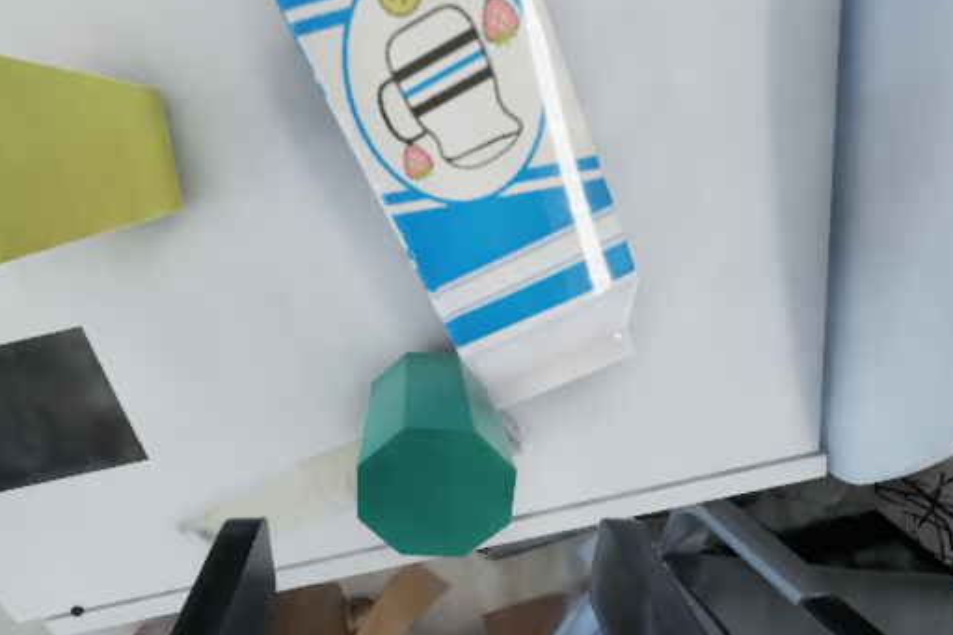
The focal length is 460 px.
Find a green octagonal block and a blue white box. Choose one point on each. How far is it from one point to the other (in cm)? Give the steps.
Green octagonal block: at (442, 434), depth: about 10.2 cm
Blue white box: at (469, 108), depth: about 7.7 cm
Difference in the image plane: about 6.1 cm
Depth difference = 10.2 - 7.7 = 2.5 cm
Straight-line distance = sqrt(difference in the image plane^2 + depth difference^2) = sqrt(6.1^2 + 2.5^2) = 6.6 cm
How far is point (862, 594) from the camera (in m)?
0.618
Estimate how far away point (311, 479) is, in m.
0.155
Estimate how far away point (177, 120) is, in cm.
11.5
